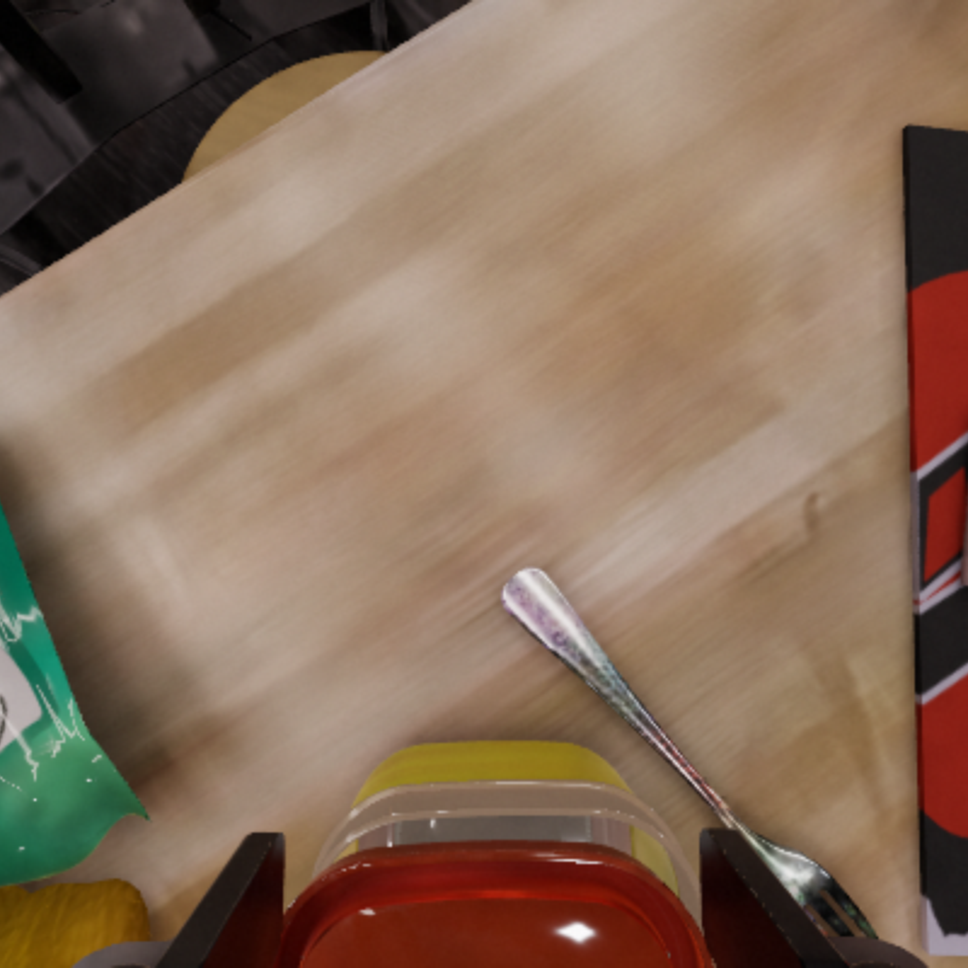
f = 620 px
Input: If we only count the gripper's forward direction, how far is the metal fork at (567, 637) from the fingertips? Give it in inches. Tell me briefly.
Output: Something like 4.3 inches.
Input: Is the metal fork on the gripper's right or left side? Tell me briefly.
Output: I'd say right.
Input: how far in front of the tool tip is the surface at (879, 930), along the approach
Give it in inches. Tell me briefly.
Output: The surface at (879, 930) is 4.5 inches ahead.
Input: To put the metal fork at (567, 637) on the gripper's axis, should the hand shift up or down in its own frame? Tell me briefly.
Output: Move the gripper up.
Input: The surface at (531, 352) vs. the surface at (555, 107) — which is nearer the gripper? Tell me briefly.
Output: I'd say the surface at (531, 352).
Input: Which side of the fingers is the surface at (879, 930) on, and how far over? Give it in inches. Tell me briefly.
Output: That's 6.0 inches to the right.
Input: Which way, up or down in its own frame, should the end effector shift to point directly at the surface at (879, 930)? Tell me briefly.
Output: You'd move down.
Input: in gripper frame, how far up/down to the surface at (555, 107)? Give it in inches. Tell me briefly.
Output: It's 9.1 inches up in the gripper's frame.
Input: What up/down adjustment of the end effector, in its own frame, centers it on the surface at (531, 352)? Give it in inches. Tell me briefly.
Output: It's 5.2 inches up.
